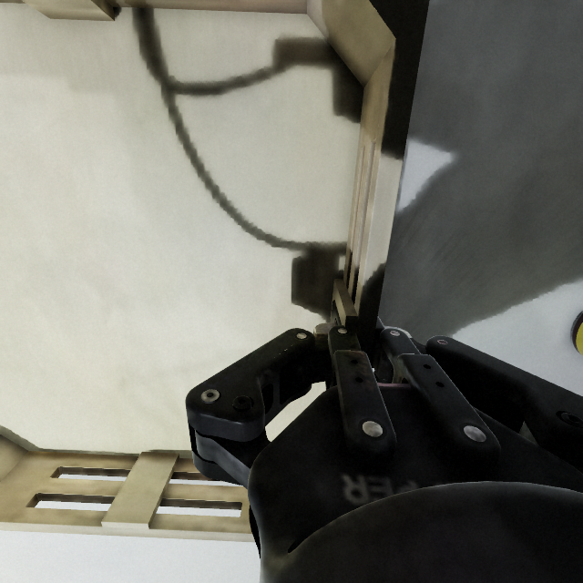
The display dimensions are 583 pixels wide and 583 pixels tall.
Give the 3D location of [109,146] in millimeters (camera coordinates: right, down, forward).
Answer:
(-96, -77, 151)

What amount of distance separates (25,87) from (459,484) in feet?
0.744

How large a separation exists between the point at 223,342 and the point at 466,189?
17.6 centimetres

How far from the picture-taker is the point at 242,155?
151mm

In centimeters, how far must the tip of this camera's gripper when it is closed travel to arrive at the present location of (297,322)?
3.4

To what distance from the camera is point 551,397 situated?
0.091 m

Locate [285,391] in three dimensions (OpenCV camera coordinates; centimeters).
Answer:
(-0.3, 4.3, 12.3)

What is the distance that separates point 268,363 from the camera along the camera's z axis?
0.103 m

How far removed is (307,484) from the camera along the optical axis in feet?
0.213

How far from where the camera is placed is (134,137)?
149mm

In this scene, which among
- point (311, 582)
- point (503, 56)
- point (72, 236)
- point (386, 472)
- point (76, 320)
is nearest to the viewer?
point (311, 582)

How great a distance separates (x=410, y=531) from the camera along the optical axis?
3.7cm

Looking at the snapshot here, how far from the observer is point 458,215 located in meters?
0.170

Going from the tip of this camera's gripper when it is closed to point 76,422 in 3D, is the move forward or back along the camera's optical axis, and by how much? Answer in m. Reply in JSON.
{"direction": "forward", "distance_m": 0.049}

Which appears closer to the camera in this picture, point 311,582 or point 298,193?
point 311,582

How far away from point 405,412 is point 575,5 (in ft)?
0.665

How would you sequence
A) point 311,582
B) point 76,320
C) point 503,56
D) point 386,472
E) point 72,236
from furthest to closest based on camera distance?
point 76,320 → point 72,236 → point 503,56 → point 386,472 → point 311,582

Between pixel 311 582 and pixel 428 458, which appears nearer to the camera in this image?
pixel 311 582

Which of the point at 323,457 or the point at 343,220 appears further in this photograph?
the point at 343,220

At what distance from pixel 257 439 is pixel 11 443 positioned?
0.272m

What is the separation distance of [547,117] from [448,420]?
17.4 cm

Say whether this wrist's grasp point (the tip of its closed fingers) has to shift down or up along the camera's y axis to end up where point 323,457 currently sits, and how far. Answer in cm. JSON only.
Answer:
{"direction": "down", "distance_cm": 2.6}

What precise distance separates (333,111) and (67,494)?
0.303m

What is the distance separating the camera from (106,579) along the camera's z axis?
312 millimetres

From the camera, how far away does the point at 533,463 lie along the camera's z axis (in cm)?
7.2

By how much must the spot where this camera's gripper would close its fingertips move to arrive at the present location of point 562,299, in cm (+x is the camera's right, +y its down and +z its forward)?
(14.4, -1.0, 1.5)

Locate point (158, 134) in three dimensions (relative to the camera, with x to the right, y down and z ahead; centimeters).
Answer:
(-6.9, -8.2, 14.9)
